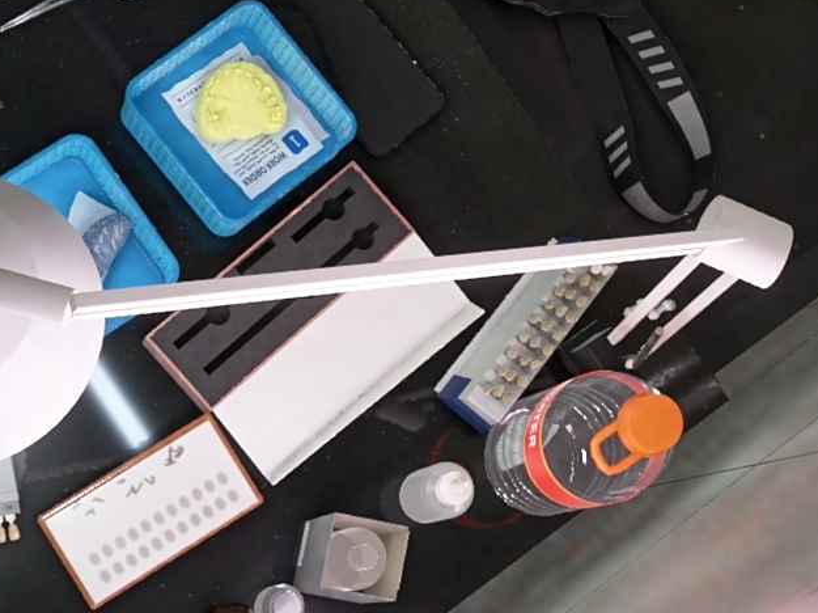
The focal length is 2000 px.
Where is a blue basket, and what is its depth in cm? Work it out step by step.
Position in the image: (164, 146)
Opposite edges: (164, 174), (307, 57)
Apparent size = √((307 - 164)² + (174 - 57)²) = 185 px
Actual size ≈ 14.0 cm
Distance from the camera = focal length × actual size / apparent size = 2000 × 14.0 / 185 = 151.4 cm
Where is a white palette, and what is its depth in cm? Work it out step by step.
Position in the image: (98, 557)
Opposite edges: (64, 564), (237, 457)
Apparent size = √((237 - 64)² + (564 - 457)²) = 203 px
Actual size ≈ 14.3 cm
Distance from the camera = focal length × actual size / apparent size = 2000 × 14.3 / 203 = 140.9 cm
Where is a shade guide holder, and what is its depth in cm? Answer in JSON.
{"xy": [550, 296], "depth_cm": 154.1}
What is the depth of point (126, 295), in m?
0.924
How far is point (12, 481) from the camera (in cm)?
143.8
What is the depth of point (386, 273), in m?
1.006
